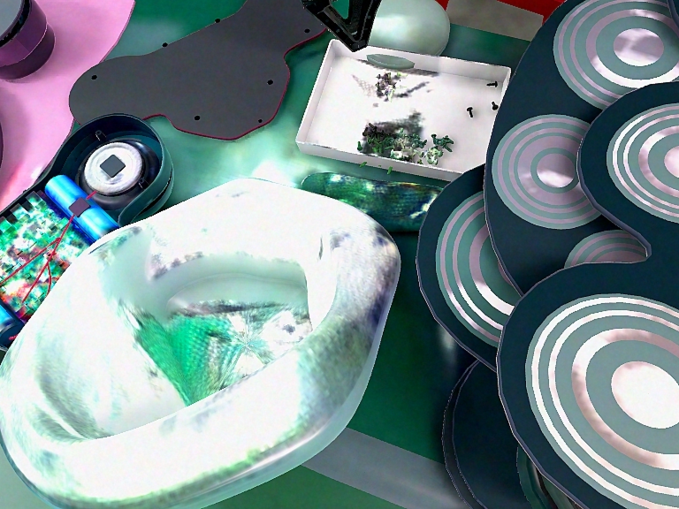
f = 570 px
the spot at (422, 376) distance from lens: 41.3 cm
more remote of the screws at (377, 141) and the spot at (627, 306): the screws at (377, 141)
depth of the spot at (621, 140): 32.9 cm
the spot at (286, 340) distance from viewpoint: 43.0 cm
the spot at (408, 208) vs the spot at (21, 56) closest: the spot at (408, 208)
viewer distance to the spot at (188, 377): 42.5 cm
